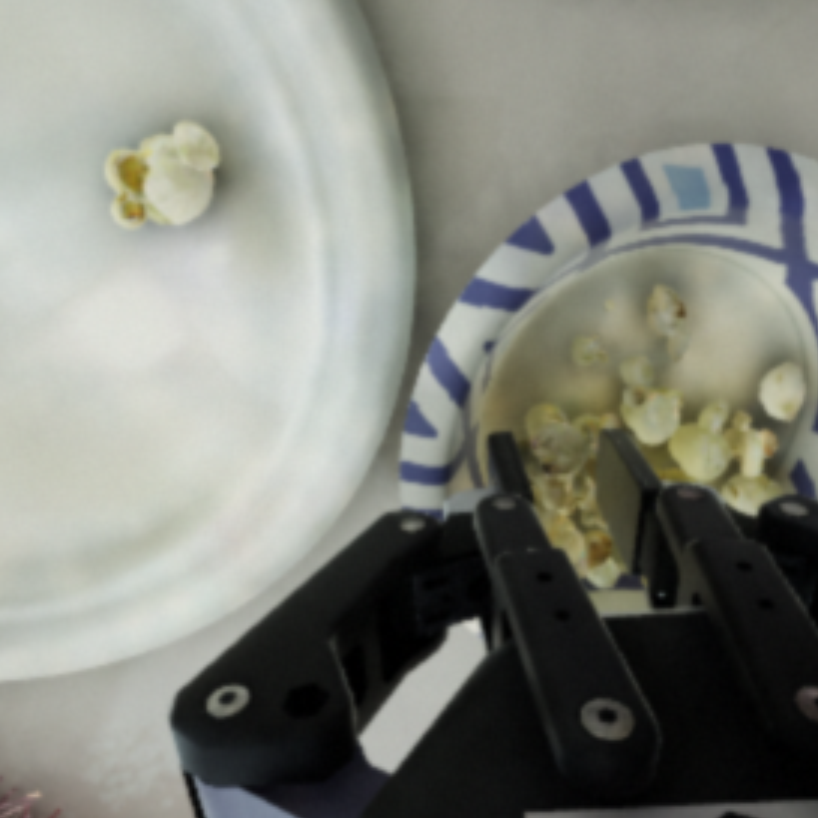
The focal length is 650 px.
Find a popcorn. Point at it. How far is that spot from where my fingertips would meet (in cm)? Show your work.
Where the fingertips would meet: at (555, 462), depth ≈ 17.2 cm
Popcorn: at (163, 196), depth ≈ 14.1 cm
Forward = object depth − fingertip depth = 14.1 − 17.2 = -3.1 cm
Right of the fingertips ≈ -9.0 cm
Down from the fingertips ≈ -5.8 cm
Straight-line distance = √(forward² + right² + down²) = √((-3.1)² + (-9.0)² + (-5.8)²) = 11.1 cm
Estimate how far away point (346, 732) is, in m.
0.081
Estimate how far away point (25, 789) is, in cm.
22.0
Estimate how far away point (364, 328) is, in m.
0.154
